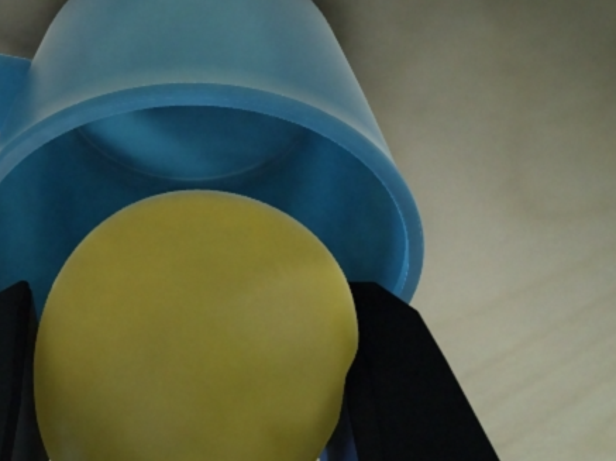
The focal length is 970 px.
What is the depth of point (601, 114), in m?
0.15
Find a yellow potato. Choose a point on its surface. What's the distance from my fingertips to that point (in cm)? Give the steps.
Where the fingertips would meet: at (192, 341), depth: about 11.8 cm
Yellow potato: at (222, 293), depth: about 9.0 cm
Forward = object depth - fingertip depth = 9.0 - 11.8 = -2.8 cm
Right of the fingertips: about 0.2 cm
Down from the fingertips: about -0.8 cm
Total distance = sqrt(forward^2 + right^2 + down^2) = sqrt((-2.8)^2 + 0.2^2 + (-0.8)^2) = 2.9 cm
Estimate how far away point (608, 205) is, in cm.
16.9
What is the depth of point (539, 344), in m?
0.20
